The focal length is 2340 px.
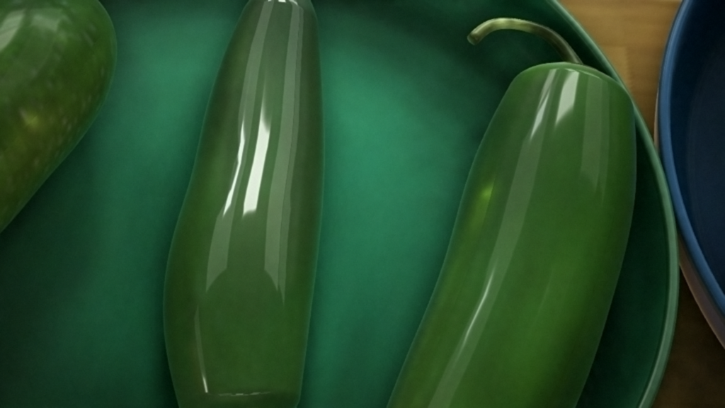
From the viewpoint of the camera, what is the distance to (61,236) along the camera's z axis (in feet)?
1.66

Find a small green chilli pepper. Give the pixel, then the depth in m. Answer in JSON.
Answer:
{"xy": [257, 194], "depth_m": 0.489}

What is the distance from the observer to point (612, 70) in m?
0.53

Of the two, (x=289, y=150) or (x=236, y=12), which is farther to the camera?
(x=236, y=12)

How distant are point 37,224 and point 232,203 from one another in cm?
4.8

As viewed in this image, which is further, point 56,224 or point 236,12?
point 236,12

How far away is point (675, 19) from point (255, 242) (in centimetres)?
12.4

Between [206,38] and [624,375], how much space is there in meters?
0.12

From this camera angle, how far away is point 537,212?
491mm

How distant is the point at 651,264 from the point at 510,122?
1.79 inches

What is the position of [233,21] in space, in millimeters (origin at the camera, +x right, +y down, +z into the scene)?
(-30, -42, 543)

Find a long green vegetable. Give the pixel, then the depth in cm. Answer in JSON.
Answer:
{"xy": [507, 246], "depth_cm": 48.8}

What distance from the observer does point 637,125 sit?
0.53 meters

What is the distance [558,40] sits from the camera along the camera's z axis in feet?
1.75

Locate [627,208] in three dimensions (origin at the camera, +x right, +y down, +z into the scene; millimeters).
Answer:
(57, 1, 504)

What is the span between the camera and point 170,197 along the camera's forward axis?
51.6 centimetres

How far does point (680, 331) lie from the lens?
528 millimetres

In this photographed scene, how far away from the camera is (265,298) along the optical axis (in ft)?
1.56
